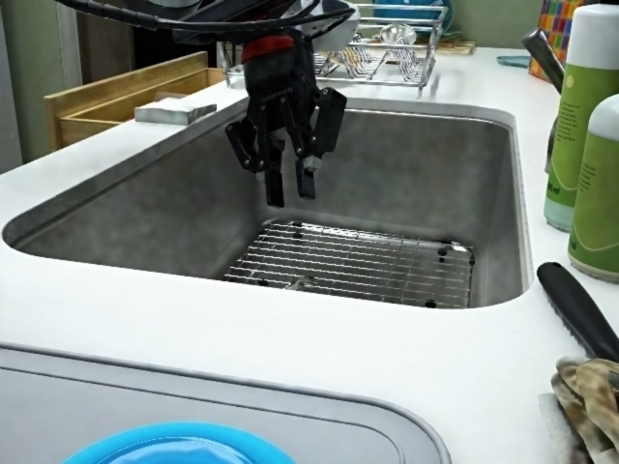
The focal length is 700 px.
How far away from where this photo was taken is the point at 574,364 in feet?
1.04

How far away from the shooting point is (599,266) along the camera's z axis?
1.619 feet

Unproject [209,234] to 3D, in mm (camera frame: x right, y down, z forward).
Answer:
(-143, 3, 1000)

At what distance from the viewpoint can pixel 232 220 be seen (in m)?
1.09

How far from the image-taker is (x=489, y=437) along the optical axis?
0.33 m

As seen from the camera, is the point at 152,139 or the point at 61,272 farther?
the point at 152,139

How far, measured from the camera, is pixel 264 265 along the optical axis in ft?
3.57

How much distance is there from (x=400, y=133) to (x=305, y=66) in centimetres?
46.9

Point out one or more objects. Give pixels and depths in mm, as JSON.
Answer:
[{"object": "sink grid rack", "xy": [263, 233], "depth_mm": 1172}, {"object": "silver dish rack", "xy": [432, 45], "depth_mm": 1095}]

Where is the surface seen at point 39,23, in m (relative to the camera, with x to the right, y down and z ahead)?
(-0.838, -0.646, 2.171)

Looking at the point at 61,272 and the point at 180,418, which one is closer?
the point at 180,418

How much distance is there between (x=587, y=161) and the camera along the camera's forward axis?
19.28 inches

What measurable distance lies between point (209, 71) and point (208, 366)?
1.77 m

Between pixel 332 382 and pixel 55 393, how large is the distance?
0.14m

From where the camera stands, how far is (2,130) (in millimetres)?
2111

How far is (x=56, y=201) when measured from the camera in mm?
645

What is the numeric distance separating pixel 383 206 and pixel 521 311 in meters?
0.75

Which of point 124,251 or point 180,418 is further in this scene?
point 124,251
